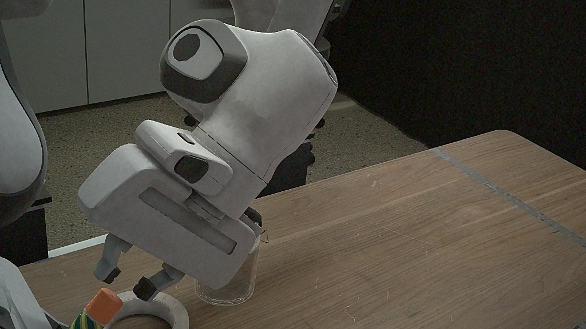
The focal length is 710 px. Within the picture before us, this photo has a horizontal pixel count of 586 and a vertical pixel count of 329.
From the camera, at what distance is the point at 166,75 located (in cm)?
69.7

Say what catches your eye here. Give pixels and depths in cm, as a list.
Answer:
- orange end cap (102, 303): 66.9 cm

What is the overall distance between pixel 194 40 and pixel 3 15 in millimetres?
345

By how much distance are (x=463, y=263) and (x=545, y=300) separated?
123mm

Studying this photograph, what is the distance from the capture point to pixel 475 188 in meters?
1.235

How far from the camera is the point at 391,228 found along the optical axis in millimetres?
1097

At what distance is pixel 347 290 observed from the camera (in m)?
0.956

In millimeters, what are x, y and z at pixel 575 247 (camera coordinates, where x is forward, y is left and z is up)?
(1105, -442, -129)

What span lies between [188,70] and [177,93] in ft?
0.100

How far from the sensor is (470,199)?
1200 mm

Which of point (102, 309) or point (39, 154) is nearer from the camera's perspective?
point (39, 154)

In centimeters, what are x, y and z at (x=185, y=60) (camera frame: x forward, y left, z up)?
(68.4, 10.4, 10.0)

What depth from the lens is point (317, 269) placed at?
3.248ft

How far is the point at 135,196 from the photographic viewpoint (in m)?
0.618

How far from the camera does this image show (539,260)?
1063mm

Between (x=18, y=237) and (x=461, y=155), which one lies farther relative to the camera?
(x=461, y=155)

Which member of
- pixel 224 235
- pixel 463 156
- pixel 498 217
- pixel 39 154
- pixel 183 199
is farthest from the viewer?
pixel 463 156

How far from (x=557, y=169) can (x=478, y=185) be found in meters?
0.191
